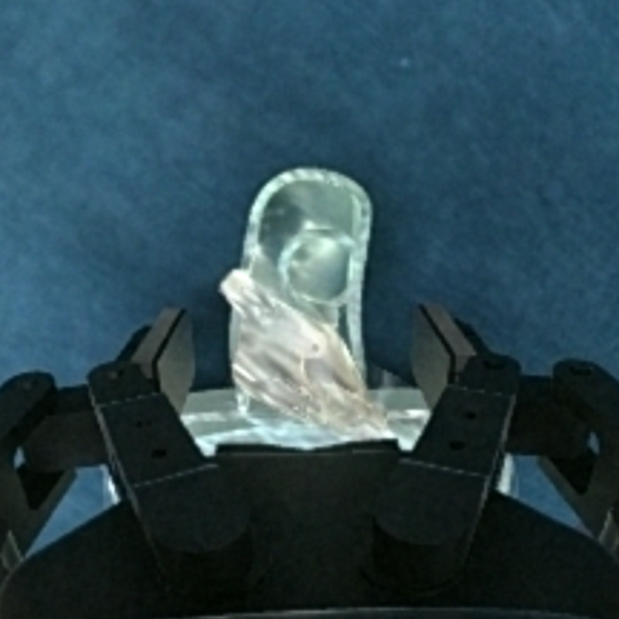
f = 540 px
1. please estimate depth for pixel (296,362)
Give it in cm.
around 13.8 cm
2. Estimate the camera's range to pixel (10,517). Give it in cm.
around 8.4 cm
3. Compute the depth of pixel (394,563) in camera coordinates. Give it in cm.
around 5.8 cm
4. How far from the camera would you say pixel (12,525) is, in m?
around 0.085 m
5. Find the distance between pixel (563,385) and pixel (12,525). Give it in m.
around 0.110 m
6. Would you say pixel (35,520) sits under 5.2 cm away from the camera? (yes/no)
no
